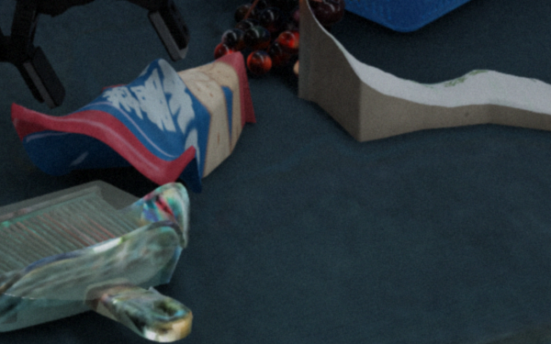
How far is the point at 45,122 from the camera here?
57.59 inches

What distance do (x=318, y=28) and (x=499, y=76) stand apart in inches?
5.13

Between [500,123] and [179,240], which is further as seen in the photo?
[500,123]

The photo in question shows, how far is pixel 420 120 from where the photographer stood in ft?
5.195

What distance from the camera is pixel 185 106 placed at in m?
1.503

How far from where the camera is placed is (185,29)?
4.880ft

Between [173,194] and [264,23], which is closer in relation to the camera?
[173,194]

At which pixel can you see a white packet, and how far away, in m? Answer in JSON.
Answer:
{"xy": [376, 98], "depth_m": 1.564}

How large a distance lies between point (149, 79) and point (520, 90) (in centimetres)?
26.9

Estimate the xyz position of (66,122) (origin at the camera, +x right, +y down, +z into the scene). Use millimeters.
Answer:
(-131, -31, 1460)

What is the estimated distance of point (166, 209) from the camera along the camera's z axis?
143.9 cm

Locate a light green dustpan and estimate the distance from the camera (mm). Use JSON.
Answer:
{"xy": [53, 261], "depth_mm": 1344}

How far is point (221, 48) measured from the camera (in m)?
1.642

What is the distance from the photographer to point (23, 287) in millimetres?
1347

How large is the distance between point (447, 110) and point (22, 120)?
0.299 meters

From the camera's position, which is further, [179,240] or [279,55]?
[279,55]

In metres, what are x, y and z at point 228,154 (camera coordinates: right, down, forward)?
(-0.031, -0.012, 1.545)

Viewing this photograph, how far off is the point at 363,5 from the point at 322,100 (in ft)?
0.424

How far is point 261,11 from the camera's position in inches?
66.52
